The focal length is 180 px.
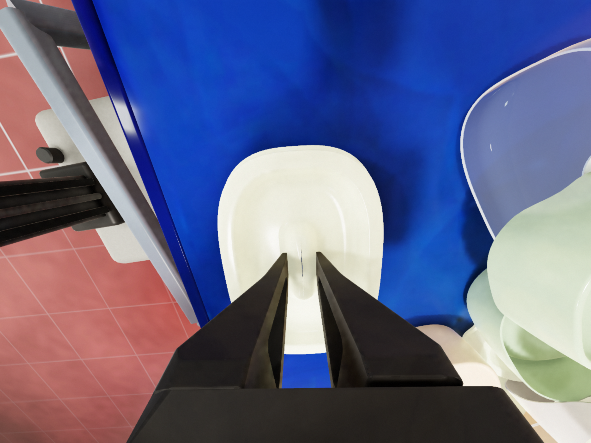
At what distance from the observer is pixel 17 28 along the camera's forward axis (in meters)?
0.230

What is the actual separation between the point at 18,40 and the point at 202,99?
1.188ft

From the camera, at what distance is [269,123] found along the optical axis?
115mm

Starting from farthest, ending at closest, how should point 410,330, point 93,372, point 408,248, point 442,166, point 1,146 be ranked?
1. point 93,372
2. point 1,146
3. point 408,248
4. point 442,166
5. point 410,330

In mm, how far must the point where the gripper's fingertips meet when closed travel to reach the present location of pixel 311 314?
46

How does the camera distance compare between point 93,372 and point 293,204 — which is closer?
point 293,204

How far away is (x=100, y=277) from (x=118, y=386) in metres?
0.832

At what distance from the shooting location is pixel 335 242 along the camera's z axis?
0.374 feet

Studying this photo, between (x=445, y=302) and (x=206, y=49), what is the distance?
0.841ft

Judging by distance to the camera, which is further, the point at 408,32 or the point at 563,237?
the point at 408,32

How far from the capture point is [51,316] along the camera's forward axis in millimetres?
947

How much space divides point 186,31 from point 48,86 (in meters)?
0.328

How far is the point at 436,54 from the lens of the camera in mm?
102

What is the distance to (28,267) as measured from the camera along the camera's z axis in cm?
84.9

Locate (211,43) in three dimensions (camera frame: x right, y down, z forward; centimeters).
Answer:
(-4.8, -10.2, 10.3)

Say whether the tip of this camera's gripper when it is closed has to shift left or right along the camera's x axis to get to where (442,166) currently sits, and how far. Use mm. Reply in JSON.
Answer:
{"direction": "right", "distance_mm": 96}

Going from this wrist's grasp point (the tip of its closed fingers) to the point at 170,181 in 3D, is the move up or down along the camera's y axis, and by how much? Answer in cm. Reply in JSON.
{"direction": "up", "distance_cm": 5.3}

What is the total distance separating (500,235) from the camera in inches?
3.82

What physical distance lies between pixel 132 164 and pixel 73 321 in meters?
1.109

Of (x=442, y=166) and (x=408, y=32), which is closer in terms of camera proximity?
(x=408, y=32)

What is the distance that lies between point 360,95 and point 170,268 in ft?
1.320

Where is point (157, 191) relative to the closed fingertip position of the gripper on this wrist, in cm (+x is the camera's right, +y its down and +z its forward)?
(-10.5, -4.7, 1.6)

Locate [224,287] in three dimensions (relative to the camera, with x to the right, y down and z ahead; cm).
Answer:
(-6.3, 5.8, 15.8)

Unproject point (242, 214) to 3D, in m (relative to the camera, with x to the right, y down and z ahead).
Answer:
(-0.030, -0.004, 0.102)

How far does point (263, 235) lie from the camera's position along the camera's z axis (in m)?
0.113

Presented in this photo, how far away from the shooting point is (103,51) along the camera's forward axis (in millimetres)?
105

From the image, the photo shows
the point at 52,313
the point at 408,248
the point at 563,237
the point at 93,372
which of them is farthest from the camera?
the point at 93,372
